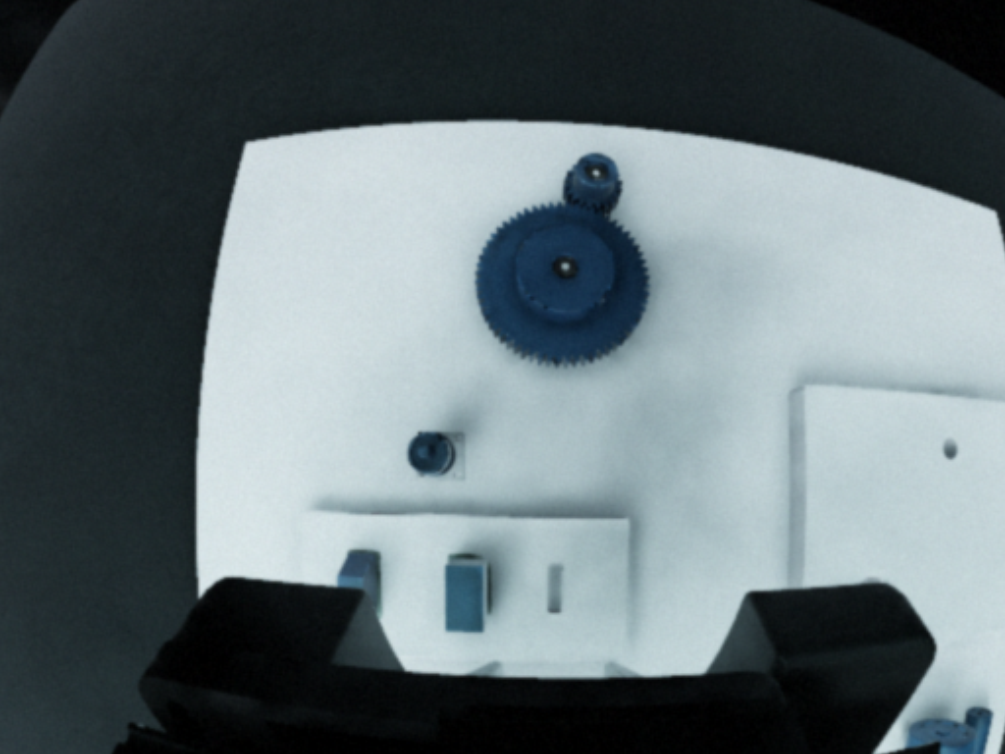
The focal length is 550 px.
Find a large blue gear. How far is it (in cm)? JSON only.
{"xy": [597, 326], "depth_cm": 18.7}
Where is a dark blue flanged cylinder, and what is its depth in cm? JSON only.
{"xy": [426, 456], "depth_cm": 15.8}
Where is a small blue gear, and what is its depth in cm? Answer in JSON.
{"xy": [589, 187], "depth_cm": 18.1}
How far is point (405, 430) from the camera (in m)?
0.19
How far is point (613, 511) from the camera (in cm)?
19.4
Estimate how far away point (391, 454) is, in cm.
19.0
